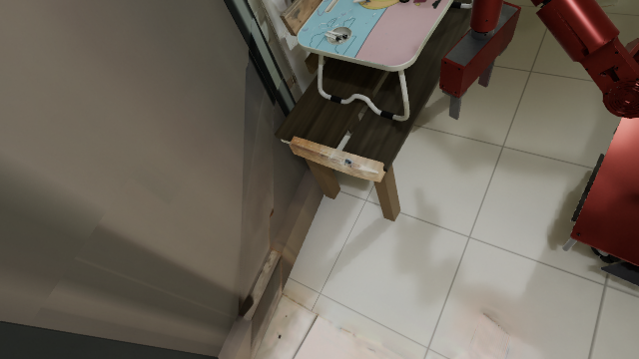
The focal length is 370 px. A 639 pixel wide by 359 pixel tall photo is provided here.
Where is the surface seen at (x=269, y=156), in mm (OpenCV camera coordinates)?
(-186, -87, 1367)

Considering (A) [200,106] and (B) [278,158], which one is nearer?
(A) [200,106]

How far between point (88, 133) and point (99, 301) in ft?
1.303

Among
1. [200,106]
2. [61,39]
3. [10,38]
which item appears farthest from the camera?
[200,106]

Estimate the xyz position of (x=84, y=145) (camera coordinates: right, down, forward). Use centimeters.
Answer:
(-47.4, -6.9, 74.7)

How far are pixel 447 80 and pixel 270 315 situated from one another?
4.022 feet

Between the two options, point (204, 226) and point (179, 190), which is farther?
point (204, 226)

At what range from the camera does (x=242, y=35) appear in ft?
3.574

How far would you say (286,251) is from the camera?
1.532 m

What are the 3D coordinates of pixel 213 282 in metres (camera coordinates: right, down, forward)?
(-0.355, 0.345, 1.237)

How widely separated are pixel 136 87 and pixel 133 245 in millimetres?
383

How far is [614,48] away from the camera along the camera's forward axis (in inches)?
19.13

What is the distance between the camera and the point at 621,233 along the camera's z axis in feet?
3.673

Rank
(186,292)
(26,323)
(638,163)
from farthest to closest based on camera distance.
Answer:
(638,163), (186,292), (26,323)

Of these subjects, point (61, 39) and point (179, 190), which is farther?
point (179, 190)

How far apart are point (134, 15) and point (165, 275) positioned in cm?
66.5

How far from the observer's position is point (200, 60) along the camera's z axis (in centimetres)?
96.8

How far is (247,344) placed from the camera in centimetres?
140.6

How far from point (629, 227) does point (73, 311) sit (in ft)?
4.975

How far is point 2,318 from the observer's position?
0.684 meters

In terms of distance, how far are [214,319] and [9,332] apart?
664 mm

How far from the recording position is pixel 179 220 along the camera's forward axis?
3.385 feet

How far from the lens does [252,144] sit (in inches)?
49.45
